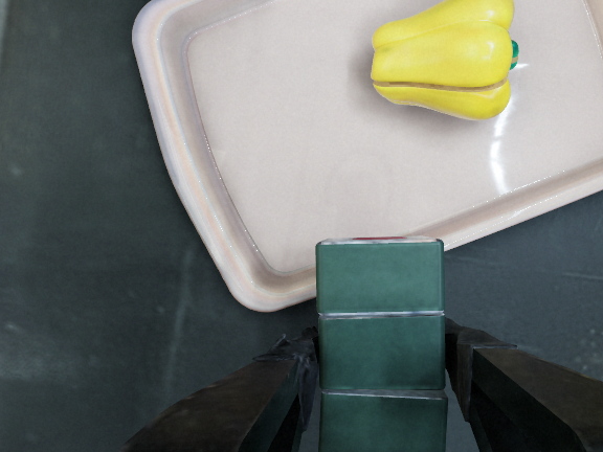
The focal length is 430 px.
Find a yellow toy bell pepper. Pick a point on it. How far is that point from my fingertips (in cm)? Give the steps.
Where the fingertips would meet: pixel (378, 333), depth ≈ 14.6 cm
Yellow toy bell pepper: pixel (422, 42), depth ≈ 16.6 cm
Ahead = object depth − fingertip depth = 16.6 − 14.6 = 2.0 cm
Right of the fingertips ≈ 1.8 cm
Down from the fingertips ≈ -10.7 cm
Total distance = √(ahead² + right² + down²) = √(2.0² + 1.8² + (-10.7)²) = 11.0 cm
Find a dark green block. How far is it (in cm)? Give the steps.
Pixel: (374, 354)
Edge pixels: (319, 353), (444, 350)
Size in pixels = √((444 − 319)² + (353 − 350)²) = 125 px
Physical size ≈ 3.6 cm
Distance = focal length × physical size / size in pixels = 430 × 3.6 / 125 = 12.4 cm
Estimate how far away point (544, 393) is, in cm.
8.4
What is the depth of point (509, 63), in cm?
16.0
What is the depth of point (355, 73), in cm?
20.5
